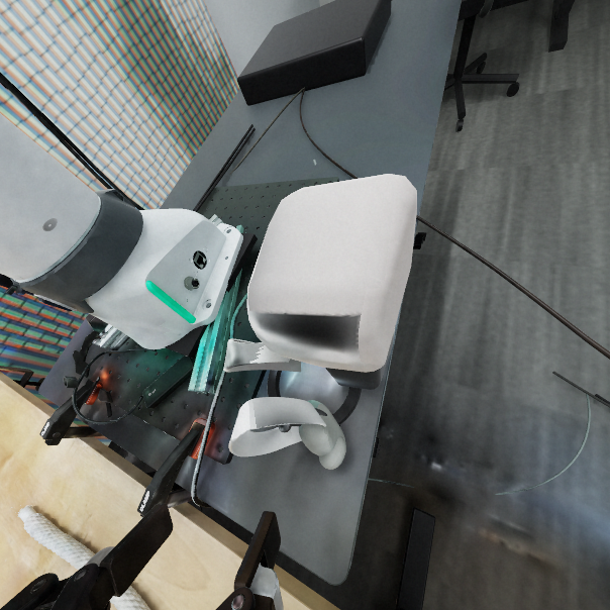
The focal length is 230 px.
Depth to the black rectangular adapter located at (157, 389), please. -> The depth is 295 mm.
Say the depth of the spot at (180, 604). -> 189 mm, roughly.
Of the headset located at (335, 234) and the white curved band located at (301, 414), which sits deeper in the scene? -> The white curved band.
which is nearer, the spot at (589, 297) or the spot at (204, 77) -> The spot at (589, 297), it seems.
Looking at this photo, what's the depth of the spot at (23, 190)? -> Maybe 183 mm.
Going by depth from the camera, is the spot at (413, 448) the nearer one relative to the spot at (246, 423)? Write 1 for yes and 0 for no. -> 0
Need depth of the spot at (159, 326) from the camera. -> 285 mm or so.
